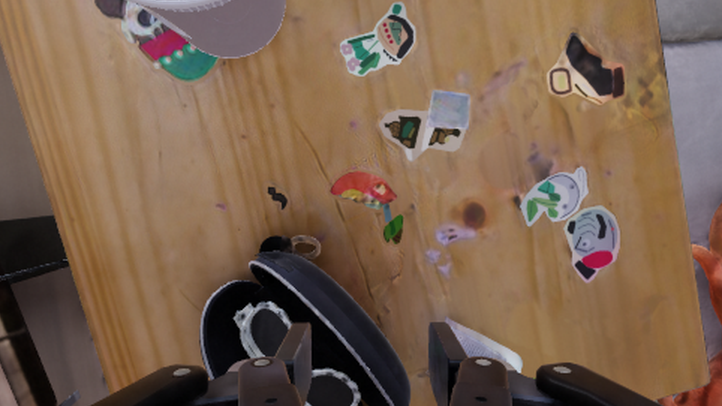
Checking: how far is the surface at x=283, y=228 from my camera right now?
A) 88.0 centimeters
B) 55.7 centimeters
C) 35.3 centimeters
C
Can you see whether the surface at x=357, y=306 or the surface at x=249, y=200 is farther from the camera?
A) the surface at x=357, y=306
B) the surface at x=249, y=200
B
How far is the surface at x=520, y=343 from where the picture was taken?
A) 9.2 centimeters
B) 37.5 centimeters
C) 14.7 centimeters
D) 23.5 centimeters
B
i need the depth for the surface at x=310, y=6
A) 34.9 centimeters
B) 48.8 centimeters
A
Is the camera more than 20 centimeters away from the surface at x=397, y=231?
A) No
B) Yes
B
